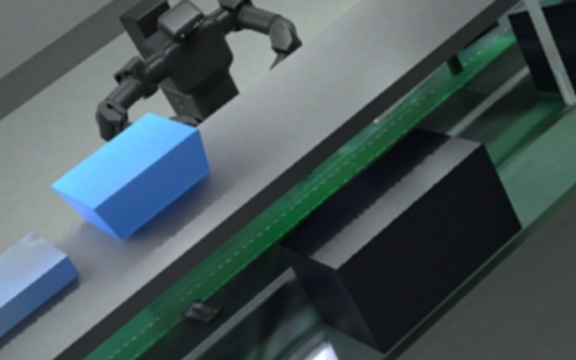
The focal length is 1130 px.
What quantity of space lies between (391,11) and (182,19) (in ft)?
2.536

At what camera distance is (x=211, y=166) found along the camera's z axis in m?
3.326

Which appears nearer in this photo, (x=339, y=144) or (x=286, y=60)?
(x=339, y=144)

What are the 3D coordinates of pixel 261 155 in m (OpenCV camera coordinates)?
(-0.077, -0.070, 3.232)

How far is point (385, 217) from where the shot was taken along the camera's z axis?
2.960m

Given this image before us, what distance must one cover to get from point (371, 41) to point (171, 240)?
961 millimetres

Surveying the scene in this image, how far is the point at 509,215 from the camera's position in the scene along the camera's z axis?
3.138 m

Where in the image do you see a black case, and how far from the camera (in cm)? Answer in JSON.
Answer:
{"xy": [383, 277], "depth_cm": 294.5}

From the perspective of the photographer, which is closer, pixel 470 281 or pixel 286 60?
pixel 470 281

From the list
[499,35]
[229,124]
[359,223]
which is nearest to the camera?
[359,223]

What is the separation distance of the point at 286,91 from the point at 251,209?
598 mm

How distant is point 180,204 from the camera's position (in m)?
3.215

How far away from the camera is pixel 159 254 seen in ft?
9.922

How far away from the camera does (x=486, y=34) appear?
168.44 inches

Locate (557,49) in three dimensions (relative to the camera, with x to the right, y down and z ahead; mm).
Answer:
(837, -406, 3525)

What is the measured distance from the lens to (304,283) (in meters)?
3.146

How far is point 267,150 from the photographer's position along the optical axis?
3.241m

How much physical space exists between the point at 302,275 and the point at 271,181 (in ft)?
0.902
